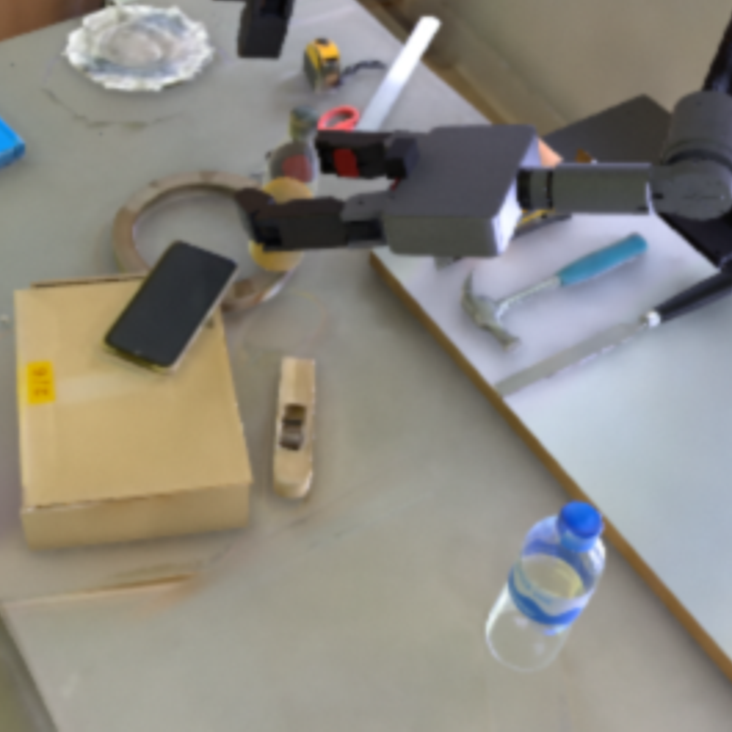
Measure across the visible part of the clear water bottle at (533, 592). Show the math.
Physical size ≈ 6.1 cm
Opposite edges: (508, 580), (579, 615)
Size in pixels = √((579 − 508)² + (615 − 580)²) = 79 px
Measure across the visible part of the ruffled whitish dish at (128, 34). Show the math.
Physical size ≈ 19.3 cm
Opposite edges: (69, 40), (212, 54)
Size in pixels = √((212 − 69)² + (54 − 40)²) = 144 px
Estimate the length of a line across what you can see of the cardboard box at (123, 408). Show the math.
Physical size ≈ 20.0 cm
Opposite edges: (19, 416), (236, 400)
Size in pixels = √((236 − 19)² + (416 − 400)²) = 218 px
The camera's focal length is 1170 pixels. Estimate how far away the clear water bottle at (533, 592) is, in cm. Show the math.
Depth = focal length × physical size / size in pixels = 1170 × 6.1 / 79 = 90.3 cm
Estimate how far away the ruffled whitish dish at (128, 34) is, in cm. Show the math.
Depth = focal length × physical size / size in pixels = 1170 × 19.3 / 144 = 156.8 cm
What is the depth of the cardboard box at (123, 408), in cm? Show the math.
Depth = focal length × physical size / size in pixels = 1170 × 20.0 / 218 = 107.3 cm
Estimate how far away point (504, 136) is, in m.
1.171
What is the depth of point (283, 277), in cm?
129.1
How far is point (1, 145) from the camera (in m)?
1.390
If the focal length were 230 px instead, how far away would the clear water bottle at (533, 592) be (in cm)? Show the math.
Depth = focal length × physical size / size in pixels = 230 × 6.1 / 79 = 17.8 cm
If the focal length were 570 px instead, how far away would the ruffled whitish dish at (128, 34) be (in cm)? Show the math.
Depth = focal length × physical size / size in pixels = 570 × 19.3 / 144 = 76.4 cm
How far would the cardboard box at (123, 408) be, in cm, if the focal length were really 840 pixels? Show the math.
Depth = focal length × physical size / size in pixels = 840 × 20.0 / 218 = 77.1 cm
